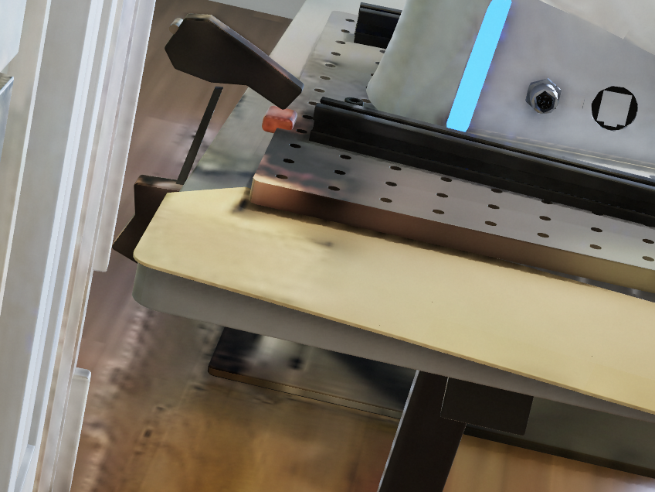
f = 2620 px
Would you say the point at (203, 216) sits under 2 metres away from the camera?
Yep.
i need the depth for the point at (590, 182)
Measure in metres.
1.28 metres.
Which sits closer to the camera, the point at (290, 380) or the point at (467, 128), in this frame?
The point at (467, 128).
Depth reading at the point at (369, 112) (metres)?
1.30 metres.
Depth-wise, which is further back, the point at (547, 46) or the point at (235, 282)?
The point at (547, 46).
